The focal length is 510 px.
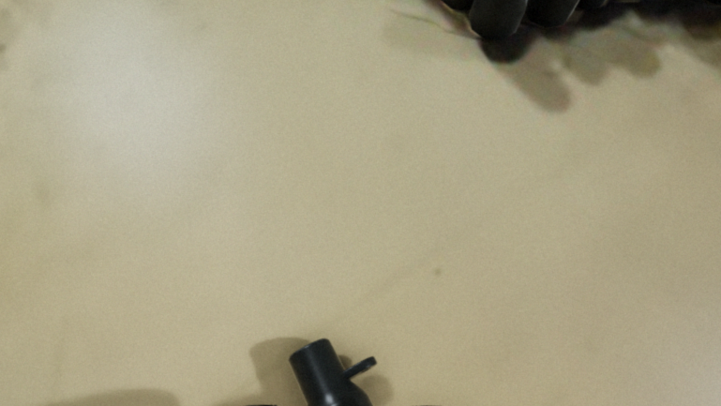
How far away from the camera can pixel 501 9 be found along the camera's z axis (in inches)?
10.06

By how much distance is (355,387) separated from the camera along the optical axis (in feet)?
0.638

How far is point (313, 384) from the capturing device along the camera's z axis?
0.629 feet

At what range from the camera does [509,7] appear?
0.836 ft

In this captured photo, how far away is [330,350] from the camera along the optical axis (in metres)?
0.200

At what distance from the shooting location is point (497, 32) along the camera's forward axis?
268 millimetres

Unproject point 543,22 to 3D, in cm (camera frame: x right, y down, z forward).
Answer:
(9.4, -9.3, 27.5)

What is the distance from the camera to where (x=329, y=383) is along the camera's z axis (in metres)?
0.191

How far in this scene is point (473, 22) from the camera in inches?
10.71

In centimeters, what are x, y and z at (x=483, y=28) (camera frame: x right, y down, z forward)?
(6.2, -8.8, 26.9)

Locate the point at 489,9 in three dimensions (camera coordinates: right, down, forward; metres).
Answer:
(0.063, -0.093, 0.258)

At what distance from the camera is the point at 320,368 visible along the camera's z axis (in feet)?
0.635
